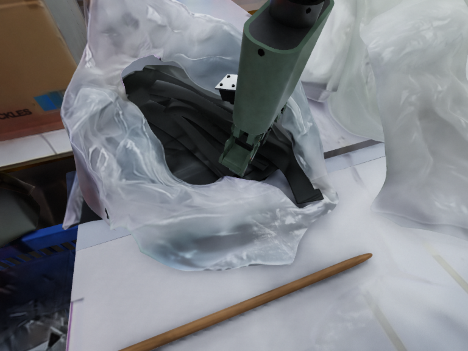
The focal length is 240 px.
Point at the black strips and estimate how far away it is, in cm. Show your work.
Location: (198, 143)
Edges: (183, 144), (196, 129)
Size in pixels = √((196 − 183)² + (144 − 129)²) = 20 px
Real size ≈ 3.5 cm
Depth = focal length × real size / size in pixels = 240 × 3.5 / 20 = 42.0 cm
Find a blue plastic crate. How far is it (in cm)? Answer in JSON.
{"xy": [50, 236], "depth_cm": 64.8}
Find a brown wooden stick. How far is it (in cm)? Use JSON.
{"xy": [184, 329], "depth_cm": 25.1}
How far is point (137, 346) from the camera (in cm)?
24.2
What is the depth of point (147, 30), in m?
0.380
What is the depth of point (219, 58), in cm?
36.6
